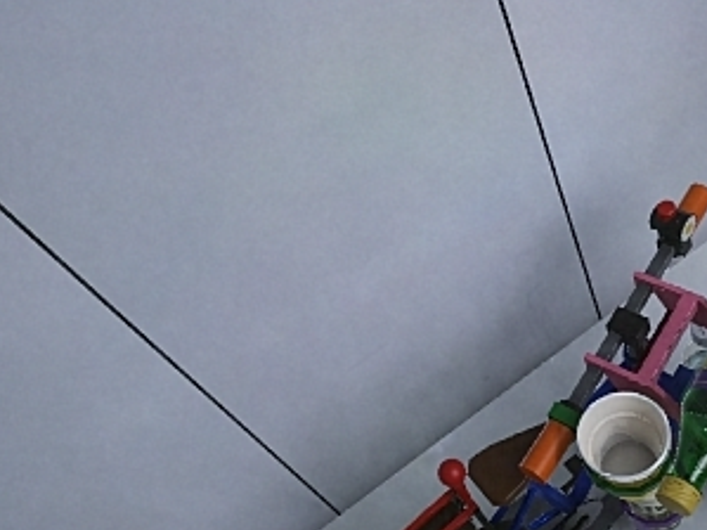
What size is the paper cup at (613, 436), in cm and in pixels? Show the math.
Actual size ~ 7.4 cm
Endpoints: (576, 436), (670, 436)
Size in the image = 670 - 576 = 94 px
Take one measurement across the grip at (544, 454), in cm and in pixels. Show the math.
Actual size ~ 5.0 cm
Endpoints: (530, 477), (563, 426)
Size in the image = sqrt((563 - 530)**2 + (477 - 426)**2) = 61 px
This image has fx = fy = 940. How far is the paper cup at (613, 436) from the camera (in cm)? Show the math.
Depth = focal length * actual size / size in the image = 940 * 7.4 / 94 = 74.0 cm
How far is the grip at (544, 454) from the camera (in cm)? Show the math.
Depth = focal length * actual size / size in the image = 940 * 5.0 / 61 = 77.0 cm
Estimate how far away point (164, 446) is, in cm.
89.9
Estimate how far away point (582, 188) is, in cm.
100.3
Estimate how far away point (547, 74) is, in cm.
86.6
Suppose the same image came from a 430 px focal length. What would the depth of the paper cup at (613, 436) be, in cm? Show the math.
Depth = focal length * actual size / size in the image = 430 * 7.4 / 94 = 33.9 cm
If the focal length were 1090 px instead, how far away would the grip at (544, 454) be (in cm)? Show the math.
Depth = focal length * actual size / size in the image = 1090 * 5.0 / 61 = 89.3 cm
